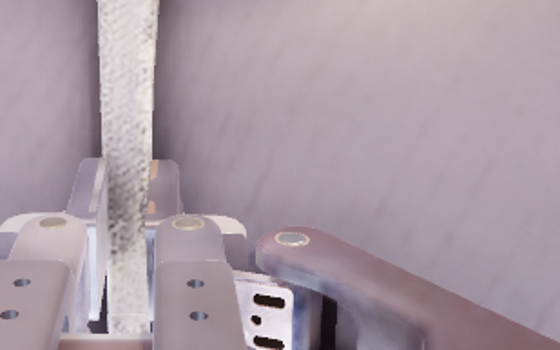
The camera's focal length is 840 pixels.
[request] Which of point column 38, row 251 and point column 455, row 289 is at the greater distance from the camera?
[reply] Point column 455, row 289
[request] If I'm looking through this camera, how far away is point column 149, row 84? I need it in centimetres.
[reply] 18.8 cm
[request] Let me check the distance from point column 38, row 251 to point column 455, row 289. I need it in centimetres.
[reply] 11.4 cm
[request] Tell me the distance from the viewpoint to point column 193, row 69. I need it in centimetres.
[reply] 20.4 cm
[request] At what distance from the camera does point column 426, row 48 appear? I need it in centimetres.
[reply] 21.1 cm
